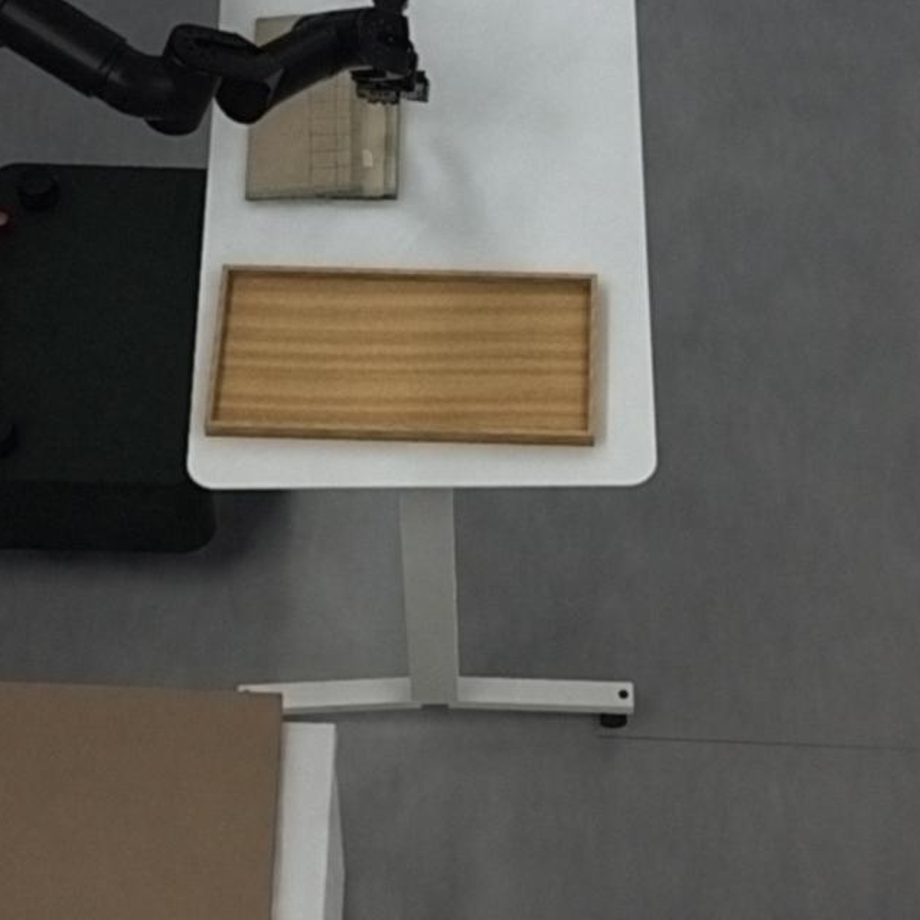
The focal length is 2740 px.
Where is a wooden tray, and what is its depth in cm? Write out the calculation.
Location: (577, 436)
Endpoints: (203, 426), (588, 437)
Size in the image = √((588 − 203)² + (437 − 426)²) = 385 px
Physical size ≈ 49.2 cm
Distance = focal length × physical size / size in the image = 2740 × 49.2 / 385 = 350.2 cm
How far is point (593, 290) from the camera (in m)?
3.623
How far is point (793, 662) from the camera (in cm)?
423.2
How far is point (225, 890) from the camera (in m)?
3.490
